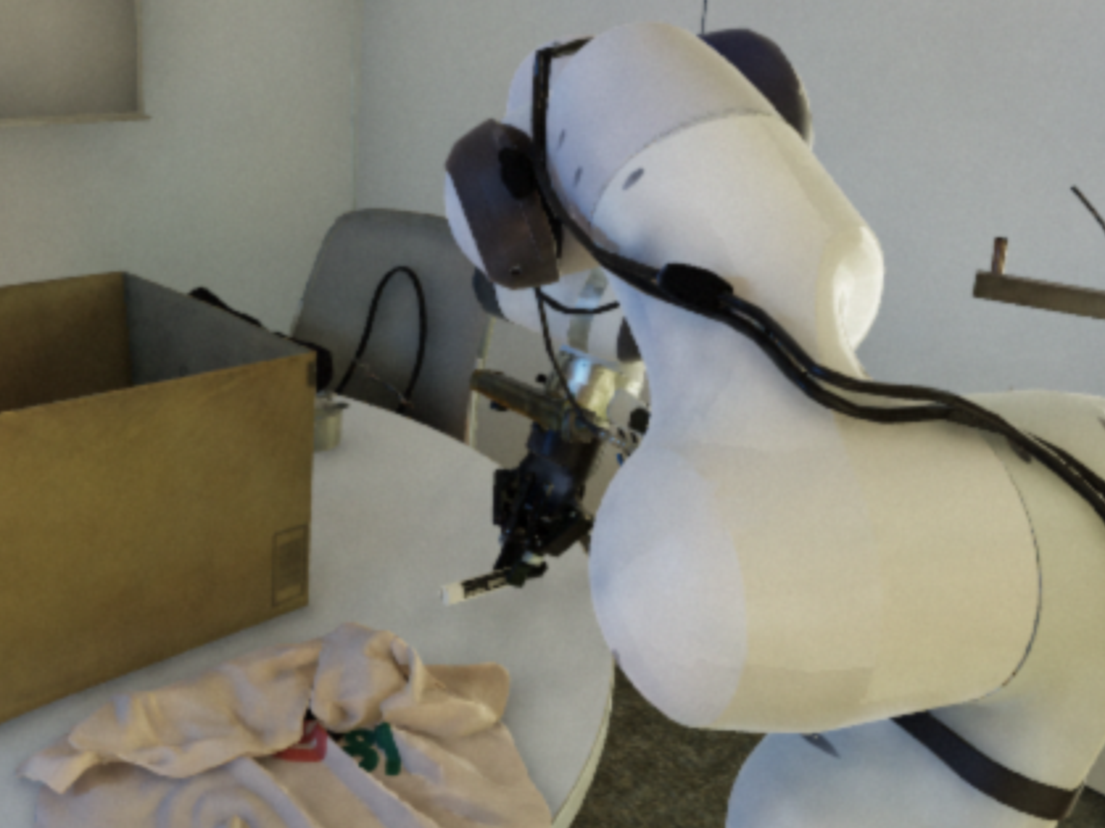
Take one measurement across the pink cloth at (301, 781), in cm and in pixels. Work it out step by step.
Actual size ≈ 38.8 cm
Endpoints: (32, 754), (548, 807)
Apparent size = √((548 − 32)² + (807 − 754)²) = 519 px
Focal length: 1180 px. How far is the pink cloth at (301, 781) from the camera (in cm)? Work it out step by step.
Depth = focal length × actual size ÷ apparent size = 1180 × 38.8 ÷ 519 = 88.2 cm
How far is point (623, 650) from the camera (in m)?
0.391
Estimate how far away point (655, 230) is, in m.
0.504
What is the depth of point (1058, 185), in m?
2.006
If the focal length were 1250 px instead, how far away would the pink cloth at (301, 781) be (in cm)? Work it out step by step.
Depth = focal length × actual size ÷ apparent size = 1250 × 38.8 ÷ 519 = 93.4 cm
